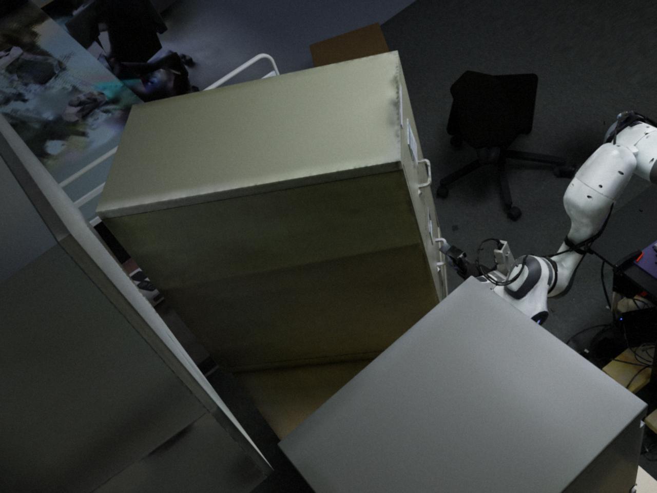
What margin of depth does the chair at 499,114 have over the beige filing cabinet at 226,229?

about 1.41 metres

From the camera's point of view, is pixel 203,244 or the flat grey panel at 113,290 farther away?

pixel 203,244

Could you check if pixel 232,295 is closer to the camera than 2.9 metres?

yes

For the log: distance between the beige filing cabinet at 226,229 and the chair at 499,114?

about 1.81 metres

How far would I have to move to get from pixel 425,294 to the flat grey panel at 113,290 in a straight line?

about 1.01 metres

How far does the camera sit from pixel 300,298?

about 1.81 metres

Give the depth of pixel 354,191 relative to the camera.

about 1.49 metres

